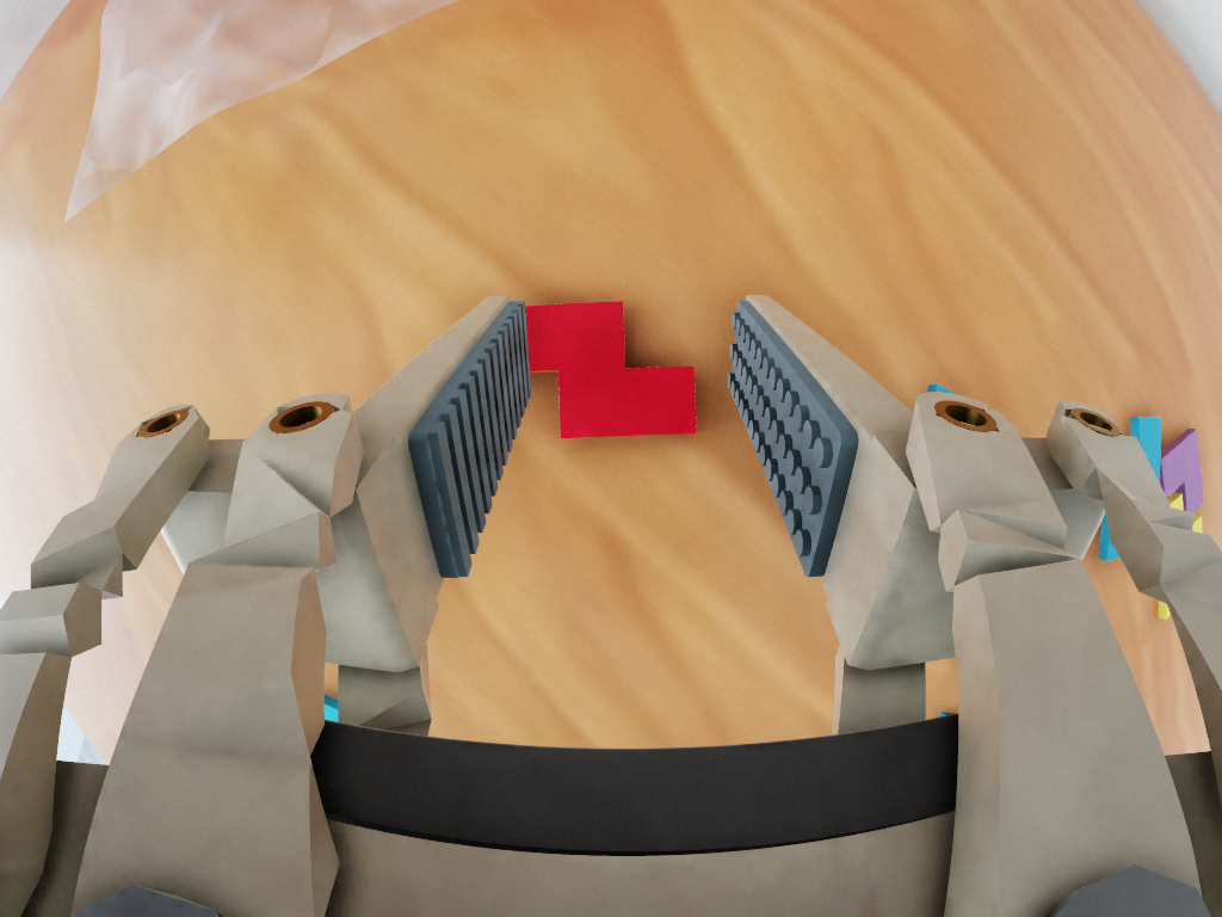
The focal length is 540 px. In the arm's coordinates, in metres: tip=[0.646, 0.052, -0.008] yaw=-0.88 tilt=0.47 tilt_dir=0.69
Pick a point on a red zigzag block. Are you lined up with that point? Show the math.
Red zigzag block: pixel (594, 399)
Going straight down, the gripper lands at: (627, 358)
Offset right in the image ~ -0.007 m
Offset up in the image ~ -0.010 m
Image right, in the arm's axes = (cos(yaw), sin(yaw)) = (cos(-0.88), sin(-0.88)) = (0.637, -0.771)
Image up, in the arm's axes = (-sin(yaw), cos(yaw)) = (0.771, 0.637)
Move = offset right * image right + offset up * image up = -0.007 * (0.637, -0.771) + (-0.010) * (0.771, 0.637) = (-0.012, -0.001) m
Target = tip + move = (0.646, 0.052) + (-0.012, -0.001) = (0.634, 0.051) m
Distance to move = sqrt((-0.012)**2 + (-0.001)**2) = 0.012 m
Lined up (within 0.02 m)? 0.012 < 0.02, so yes
